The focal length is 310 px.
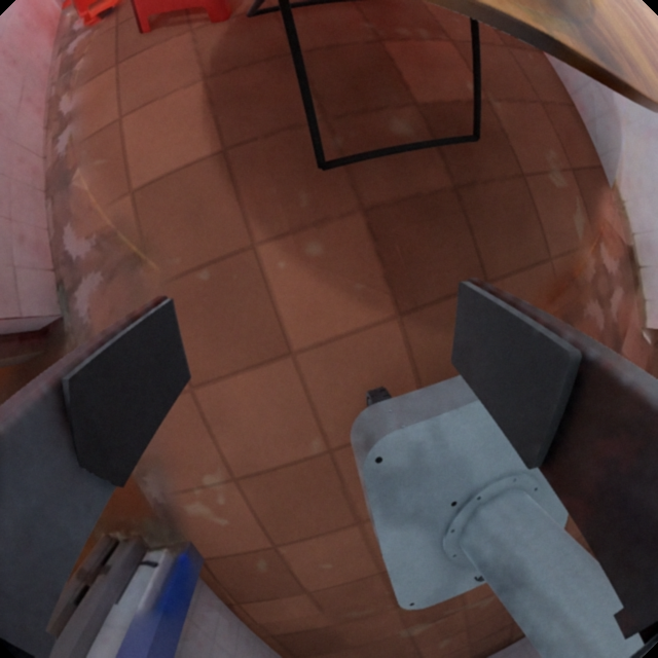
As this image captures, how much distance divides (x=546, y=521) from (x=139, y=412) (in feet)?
2.06

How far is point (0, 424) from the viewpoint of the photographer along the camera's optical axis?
0.088 ft

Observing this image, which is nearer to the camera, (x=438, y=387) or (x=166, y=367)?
(x=166, y=367)

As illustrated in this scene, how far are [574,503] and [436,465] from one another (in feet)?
1.69

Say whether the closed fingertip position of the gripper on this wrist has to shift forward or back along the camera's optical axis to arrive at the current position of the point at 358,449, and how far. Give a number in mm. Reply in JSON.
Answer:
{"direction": "forward", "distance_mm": 436}

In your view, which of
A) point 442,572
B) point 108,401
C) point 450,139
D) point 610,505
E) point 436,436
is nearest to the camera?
point 610,505

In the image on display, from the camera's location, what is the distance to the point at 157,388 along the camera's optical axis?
76mm

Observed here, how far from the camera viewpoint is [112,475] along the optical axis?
50 millimetres

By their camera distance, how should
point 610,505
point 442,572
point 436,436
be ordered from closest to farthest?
point 610,505, point 436,436, point 442,572

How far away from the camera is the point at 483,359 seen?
7.6 cm

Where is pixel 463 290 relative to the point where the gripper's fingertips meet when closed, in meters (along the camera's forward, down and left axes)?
(-0.008, -0.012, -0.043)

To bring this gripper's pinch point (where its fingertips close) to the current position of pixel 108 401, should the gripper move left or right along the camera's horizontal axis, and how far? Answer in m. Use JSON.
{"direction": "left", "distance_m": 0.043}

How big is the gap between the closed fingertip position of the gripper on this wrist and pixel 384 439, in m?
0.43

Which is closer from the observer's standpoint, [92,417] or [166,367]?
[92,417]

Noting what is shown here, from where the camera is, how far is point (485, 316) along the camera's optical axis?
74mm

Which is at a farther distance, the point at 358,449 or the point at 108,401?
the point at 358,449

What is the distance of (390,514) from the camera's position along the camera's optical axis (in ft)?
1.61

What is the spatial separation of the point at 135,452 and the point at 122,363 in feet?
0.07

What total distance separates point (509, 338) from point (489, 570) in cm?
58.3

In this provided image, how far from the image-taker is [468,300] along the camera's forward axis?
3.31 inches

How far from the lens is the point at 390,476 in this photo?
483 millimetres

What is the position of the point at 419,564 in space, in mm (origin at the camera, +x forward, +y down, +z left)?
(514, 502, -194)

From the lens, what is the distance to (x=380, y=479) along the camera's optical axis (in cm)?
48.2

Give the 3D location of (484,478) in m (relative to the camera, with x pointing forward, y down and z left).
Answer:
(0.504, 0.288, -0.300)

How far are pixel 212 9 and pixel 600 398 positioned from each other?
4.312 feet

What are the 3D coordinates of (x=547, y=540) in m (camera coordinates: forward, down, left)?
(0.342, 0.348, -0.360)

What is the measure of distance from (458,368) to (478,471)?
0.54 meters
